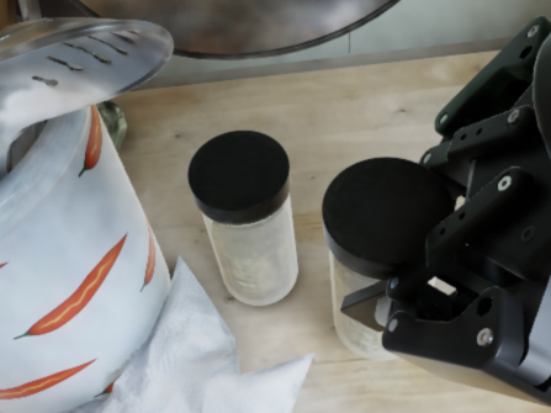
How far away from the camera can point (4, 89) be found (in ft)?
0.54

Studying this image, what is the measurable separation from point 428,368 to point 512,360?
0.05m

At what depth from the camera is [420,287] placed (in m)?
0.22

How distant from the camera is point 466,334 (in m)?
0.17

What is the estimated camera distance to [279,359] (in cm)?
34.3

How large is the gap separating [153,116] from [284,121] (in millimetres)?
100

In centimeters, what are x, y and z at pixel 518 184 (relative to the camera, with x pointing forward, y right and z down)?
(17.8, 7.0, -0.6)

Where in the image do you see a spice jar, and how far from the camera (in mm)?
(254, 266), 322 mm

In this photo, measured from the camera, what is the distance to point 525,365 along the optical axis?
0.520 ft

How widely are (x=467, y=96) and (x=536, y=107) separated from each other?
3.58 inches

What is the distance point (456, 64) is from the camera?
0.46 metres

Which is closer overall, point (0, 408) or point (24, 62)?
point (24, 62)

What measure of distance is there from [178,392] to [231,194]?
0.10m

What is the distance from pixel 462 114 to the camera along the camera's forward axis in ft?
0.81

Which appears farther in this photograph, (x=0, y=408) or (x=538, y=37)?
(x=0, y=408)

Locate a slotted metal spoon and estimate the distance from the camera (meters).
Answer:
(6, 107), 0.171 meters

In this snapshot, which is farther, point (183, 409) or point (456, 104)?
point (183, 409)

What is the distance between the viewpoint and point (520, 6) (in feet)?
1.49

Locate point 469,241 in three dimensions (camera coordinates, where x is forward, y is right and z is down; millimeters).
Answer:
(193, 61, 11)
